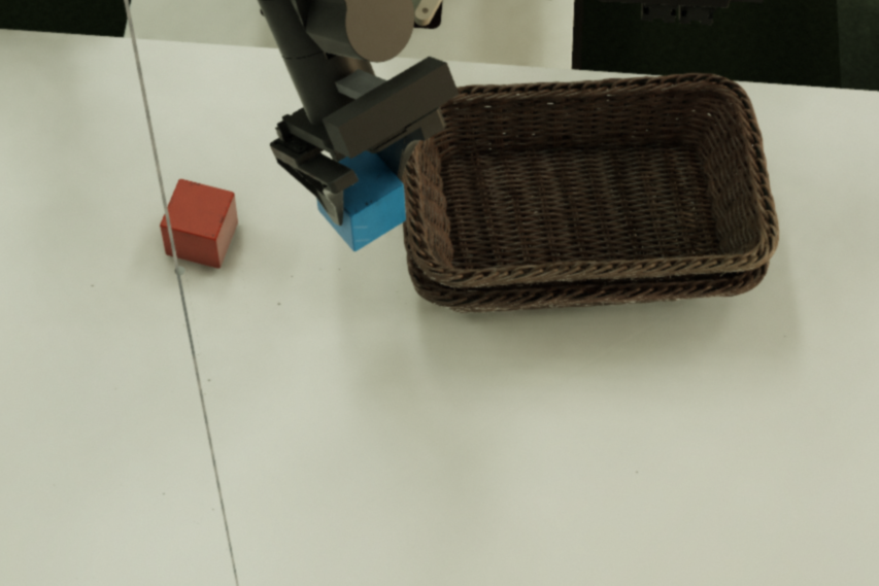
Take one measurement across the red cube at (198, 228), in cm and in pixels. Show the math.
True size ~ 6.9 cm
Edges: (190, 261), (210, 186)
Size in the image = sqrt((210 - 190)**2 + (261 - 186)**2) = 78 px
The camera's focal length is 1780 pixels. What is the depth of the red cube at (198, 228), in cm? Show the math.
Depth = focal length * true size / size in the image = 1780 * 6.9 / 78 = 157.5 cm
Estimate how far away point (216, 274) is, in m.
1.53
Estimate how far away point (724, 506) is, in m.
1.42
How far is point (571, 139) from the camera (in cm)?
154.0
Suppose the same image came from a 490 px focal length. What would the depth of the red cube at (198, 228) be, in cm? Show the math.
Depth = focal length * true size / size in the image = 490 * 6.9 / 78 = 43.3 cm
